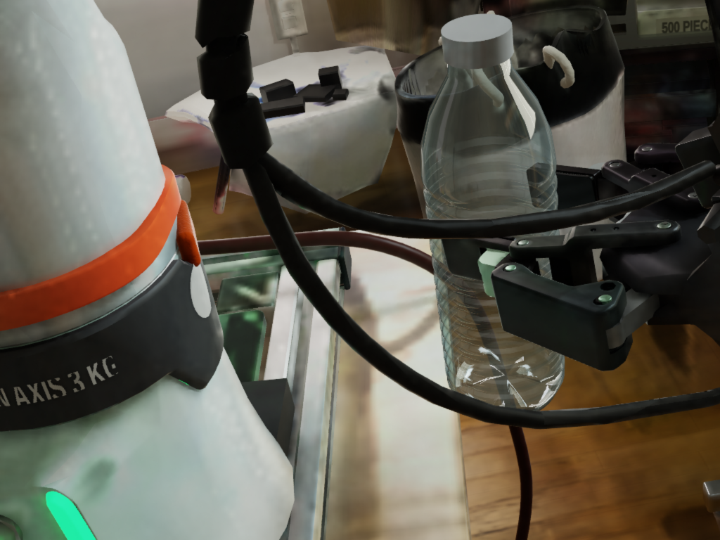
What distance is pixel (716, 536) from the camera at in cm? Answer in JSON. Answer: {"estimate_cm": 139.5}
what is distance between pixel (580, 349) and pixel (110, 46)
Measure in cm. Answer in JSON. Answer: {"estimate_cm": 20.1}
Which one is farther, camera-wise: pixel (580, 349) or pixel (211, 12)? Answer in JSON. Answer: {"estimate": "pixel (580, 349)"}
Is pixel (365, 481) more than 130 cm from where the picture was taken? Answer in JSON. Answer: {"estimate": false}
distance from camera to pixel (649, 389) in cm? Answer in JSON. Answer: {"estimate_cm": 164.7}
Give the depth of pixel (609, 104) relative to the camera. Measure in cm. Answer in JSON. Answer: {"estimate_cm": 183.0}
